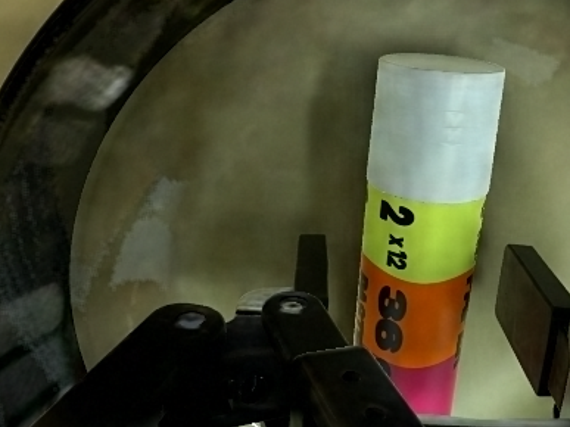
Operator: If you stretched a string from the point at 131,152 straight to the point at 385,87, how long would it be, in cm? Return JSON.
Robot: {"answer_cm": 6.1}
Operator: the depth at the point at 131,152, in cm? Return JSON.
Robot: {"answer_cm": 15.4}
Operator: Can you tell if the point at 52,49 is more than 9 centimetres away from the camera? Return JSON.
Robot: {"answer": true}
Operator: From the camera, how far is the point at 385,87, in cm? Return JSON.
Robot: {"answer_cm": 14.0}
